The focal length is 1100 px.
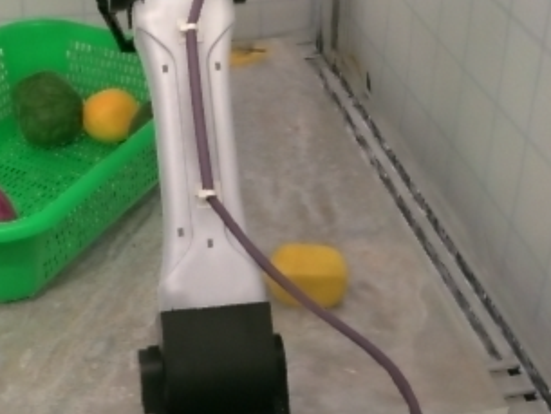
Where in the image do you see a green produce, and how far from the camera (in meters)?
[51, 93], 1.114 meters

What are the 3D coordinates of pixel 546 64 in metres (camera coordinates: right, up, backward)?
(0.219, 0.115, -0.897)

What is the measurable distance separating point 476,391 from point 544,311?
142 millimetres

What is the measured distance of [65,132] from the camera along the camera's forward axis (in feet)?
3.64

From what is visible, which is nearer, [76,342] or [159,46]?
[159,46]

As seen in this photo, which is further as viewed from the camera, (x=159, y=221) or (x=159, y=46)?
(x=159, y=221)

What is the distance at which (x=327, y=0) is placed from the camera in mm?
1379

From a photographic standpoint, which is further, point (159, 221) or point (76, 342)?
point (159, 221)

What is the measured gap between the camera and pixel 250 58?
1.33m

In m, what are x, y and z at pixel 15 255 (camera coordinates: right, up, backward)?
(-0.209, -0.039, -0.872)

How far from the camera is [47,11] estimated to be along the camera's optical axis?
52.60 inches

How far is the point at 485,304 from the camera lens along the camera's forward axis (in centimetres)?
102.0

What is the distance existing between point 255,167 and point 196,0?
0.45m

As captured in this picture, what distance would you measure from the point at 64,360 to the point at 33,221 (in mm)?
113

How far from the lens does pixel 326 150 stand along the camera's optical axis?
45.12 inches

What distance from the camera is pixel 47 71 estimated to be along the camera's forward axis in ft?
3.75

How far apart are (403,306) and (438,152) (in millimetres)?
272

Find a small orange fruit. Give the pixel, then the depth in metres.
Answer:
[109, 109], 1.108 metres

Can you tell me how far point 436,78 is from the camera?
1135mm

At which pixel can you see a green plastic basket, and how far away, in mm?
[20,268], 885 mm
